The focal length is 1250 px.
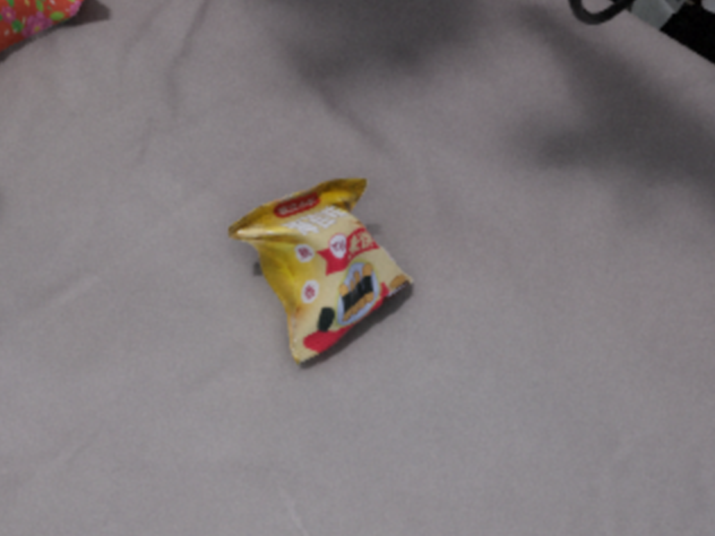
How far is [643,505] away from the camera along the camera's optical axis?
650 mm

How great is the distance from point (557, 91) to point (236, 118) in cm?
21.3

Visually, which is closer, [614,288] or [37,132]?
[37,132]

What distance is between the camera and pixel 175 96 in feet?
2.34

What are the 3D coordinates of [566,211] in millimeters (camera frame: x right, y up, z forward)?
(124, 33, 744)

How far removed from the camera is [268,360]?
640 millimetres

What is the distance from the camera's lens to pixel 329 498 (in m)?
0.61

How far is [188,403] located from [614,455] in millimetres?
228

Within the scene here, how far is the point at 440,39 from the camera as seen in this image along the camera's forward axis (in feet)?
2.62

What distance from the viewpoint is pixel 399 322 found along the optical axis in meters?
0.67

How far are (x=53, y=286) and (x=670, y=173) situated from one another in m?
0.39

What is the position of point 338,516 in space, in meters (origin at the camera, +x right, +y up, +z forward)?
(-0.009, -0.122, 0.605)

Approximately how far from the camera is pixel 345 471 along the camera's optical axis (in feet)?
2.03

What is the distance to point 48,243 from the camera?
64.4 centimetres

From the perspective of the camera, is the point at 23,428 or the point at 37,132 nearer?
the point at 23,428

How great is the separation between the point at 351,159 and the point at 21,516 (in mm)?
281
